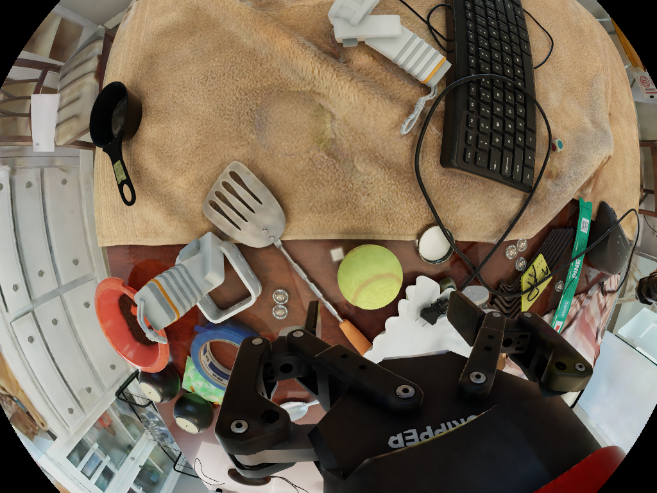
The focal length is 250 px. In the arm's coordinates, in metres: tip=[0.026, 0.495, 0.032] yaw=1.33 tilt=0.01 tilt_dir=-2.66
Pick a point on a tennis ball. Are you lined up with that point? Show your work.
Tennis ball: at (368, 264)
Spot straight below the gripper: (374, 277)
Gap right in the image ≈ -0.004 m
Gap up in the image ≈ 0.011 m
Image right, in the arm's axes = (cos(yaw), sin(yaw)) = (cos(1.33), sin(1.33)) = (0.238, 0.971)
Image up, in the arm's axes = (-sin(yaw), cos(yaw)) = (-0.971, 0.238)
Move = gap right * image right + gap up * image up = -0.004 * (0.238, 0.971) + 0.011 * (-0.971, 0.238) = (-0.012, -0.001) m
New position = tip + move = (0.026, 0.495) + (-0.012, -0.001) = (0.014, 0.494) m
Length of the move = sqrt((-0.012)^2 + (-0.001)^2) = 0.012 m
Lined up (within 0.02 m)? 0.012 < 0.02, so yes
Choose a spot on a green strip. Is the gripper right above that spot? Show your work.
Green strip: at (574, 277)
Spot straight below the gripper: (374, 277)
Gap right in the image ≈ 0.321 m
Gap up in the image ≈ -0.040 m
Image right, in the arm's axes = (cos(yaw), sin(yaw)) = (cos(1.33), sin(1.33)) = (0.238, 0.971)
Image up, in the arm's axes = (-sin(yaw), cos(yaw)) = (-0.971, 0.238)
Move = gap right * image right + gap up * image up = 0.321 * (0.238, 0.971) + (-0.040) * (-0.971, 0.238) = (0.115, 0.302) m
New position = tip + move = (0.026, 0.495) + (0.115, 0.302) = (0.141, 0.797) m
Length of the move = sqrt(0.115^2 + 0.302^2) = 0.323 m
Lined up (within 0.02 m)? 0.323 >= 0.02, so no
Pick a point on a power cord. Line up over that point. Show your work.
Power cord: at (425, 193)
Spot straight below the gripper: (374, 277)
Gap right in the image ≈ 0.061 m
Gap up in the image ≈ 0.070 m
Image right, in the arm's axes = (cos(yaw), sin(yaw)) = (cos(1.33), sin(1.33)) = (0.238, 0.971)
Image up, in the arm's axes = (-sin(yaw), cos(yaw)) = (-0.971, 0.238)
Move = gap right * image right + gap up * image up = 0.061 * (0.238, 0.971) + 0.070 * (-0.971, 0.238) = (-0.053, 0.076) m
New position = tip + move = (0.026, 0.495) + (-0.053, 0.076) = (-0.027, 0.571) m
Length of the move = sqrt((-0.053)^2 + 0.076^2) = 0.093 m
Already lined up (within 0.02 m)? 0.093 >= 0.02, so no
